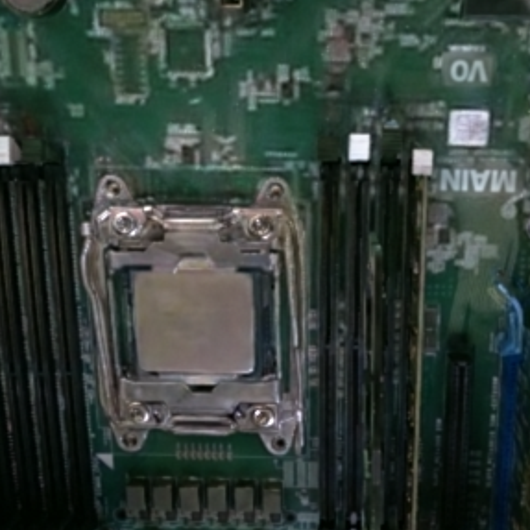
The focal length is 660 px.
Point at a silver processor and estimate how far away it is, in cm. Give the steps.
Position in the image: (194, 314)
Opposite edges: (125, 324), (274, 321)
Size in pixels = √((274 − 125)² + (324 − 321)²) = 149 px
Actual size ≈ 5.4 cm
Depth = focal length × actual size / size in pixels = 660 × 5.4 / 149 = 23.9 cm
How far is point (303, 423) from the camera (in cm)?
24.7
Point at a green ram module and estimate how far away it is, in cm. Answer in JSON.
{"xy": [412, 418], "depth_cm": 22.7}
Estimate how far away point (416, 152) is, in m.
0.209
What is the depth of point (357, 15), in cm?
21.9
